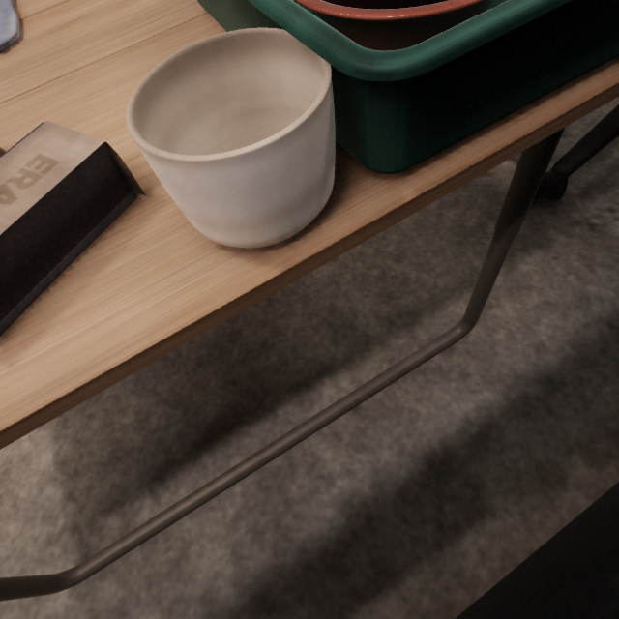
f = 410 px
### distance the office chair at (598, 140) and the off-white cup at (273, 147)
about 0.731 metres

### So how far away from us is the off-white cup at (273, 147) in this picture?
about 0.165 metres

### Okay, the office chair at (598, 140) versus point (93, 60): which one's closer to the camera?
point (93, 60)

